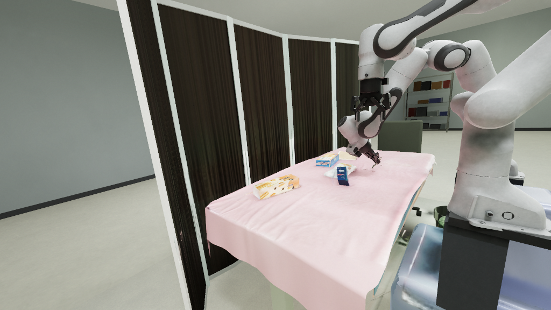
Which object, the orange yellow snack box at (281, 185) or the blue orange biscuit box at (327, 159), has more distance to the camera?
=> the blue orange biscuit box
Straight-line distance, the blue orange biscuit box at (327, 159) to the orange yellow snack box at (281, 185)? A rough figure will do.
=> 50 centimetres
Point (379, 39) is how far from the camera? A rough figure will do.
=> 62 centimetres
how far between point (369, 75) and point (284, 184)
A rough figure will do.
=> 59 centimetres
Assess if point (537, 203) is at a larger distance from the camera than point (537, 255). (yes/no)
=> no
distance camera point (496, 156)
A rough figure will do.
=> 56 centimetres
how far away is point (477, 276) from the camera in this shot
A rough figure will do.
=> 63 centimetres
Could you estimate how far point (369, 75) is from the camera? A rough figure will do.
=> 74 centimetres
